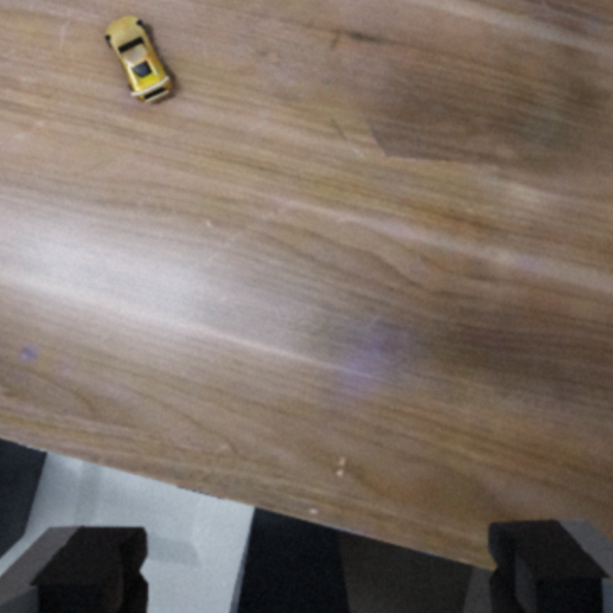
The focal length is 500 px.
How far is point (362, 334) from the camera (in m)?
0.364
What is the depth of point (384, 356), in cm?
36.3
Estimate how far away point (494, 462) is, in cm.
36.0
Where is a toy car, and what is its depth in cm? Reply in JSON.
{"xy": [140, 64], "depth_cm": 35.6}
